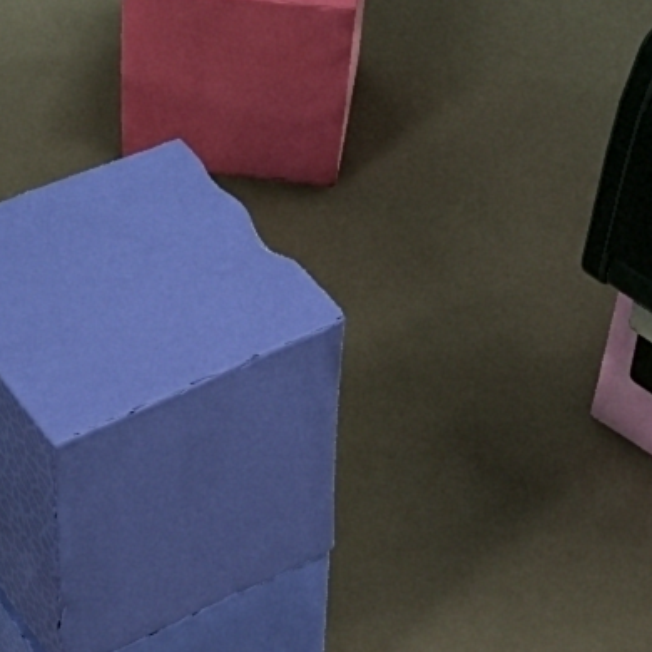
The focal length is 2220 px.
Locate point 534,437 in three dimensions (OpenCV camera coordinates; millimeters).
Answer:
(50, 27, 536)

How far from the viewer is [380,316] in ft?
1.85

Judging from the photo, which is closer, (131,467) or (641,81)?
(131,467)

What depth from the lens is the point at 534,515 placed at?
51.7cm

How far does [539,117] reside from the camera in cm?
62.7

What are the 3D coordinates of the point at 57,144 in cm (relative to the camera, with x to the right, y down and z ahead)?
(-7.3, -4.9, 60.7)

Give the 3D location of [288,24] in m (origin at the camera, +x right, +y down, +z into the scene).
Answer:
(-0.010, -0.076, 0.564)

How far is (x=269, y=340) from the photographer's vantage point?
0.38 m

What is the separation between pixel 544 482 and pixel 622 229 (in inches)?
3.86

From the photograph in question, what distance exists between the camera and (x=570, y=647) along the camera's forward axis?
1.606ft

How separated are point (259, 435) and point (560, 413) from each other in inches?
6.50

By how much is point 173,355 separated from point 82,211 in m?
0.04

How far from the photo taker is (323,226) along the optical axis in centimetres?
58.8

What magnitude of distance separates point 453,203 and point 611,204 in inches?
6.12

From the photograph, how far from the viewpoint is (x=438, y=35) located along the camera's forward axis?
652 millimetres

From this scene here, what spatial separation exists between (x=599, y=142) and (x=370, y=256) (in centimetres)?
8.2

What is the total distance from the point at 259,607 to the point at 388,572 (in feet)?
0.26

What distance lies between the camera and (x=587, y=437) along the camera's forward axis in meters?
0.54

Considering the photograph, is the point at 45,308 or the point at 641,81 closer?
the point at 45,308

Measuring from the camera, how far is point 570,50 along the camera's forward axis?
0.65 m
